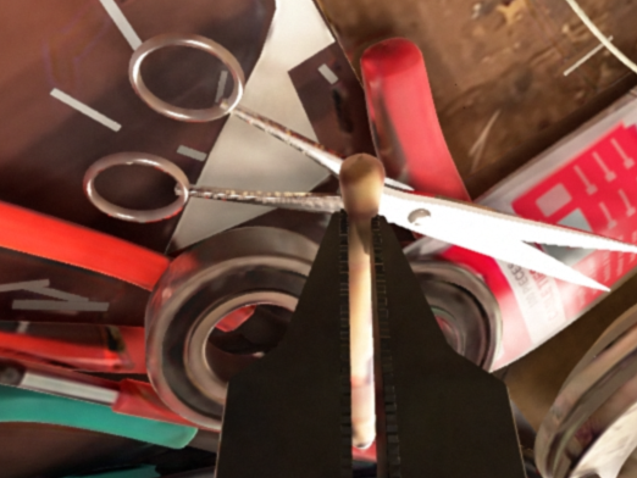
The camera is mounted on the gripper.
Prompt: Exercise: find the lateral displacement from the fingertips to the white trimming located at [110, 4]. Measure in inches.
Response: left: 2.2 inches

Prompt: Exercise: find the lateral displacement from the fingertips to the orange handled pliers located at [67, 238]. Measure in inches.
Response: left: 2.9 inches

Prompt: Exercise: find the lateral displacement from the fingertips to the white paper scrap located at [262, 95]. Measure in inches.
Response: left: 0.9 inches

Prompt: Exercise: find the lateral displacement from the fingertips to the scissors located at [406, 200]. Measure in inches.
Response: right: 0.7 inches

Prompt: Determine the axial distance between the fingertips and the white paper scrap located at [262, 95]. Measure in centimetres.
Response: 8.0 centimetres

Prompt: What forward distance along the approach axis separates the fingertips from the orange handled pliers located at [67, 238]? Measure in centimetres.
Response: 5.1 centimetres

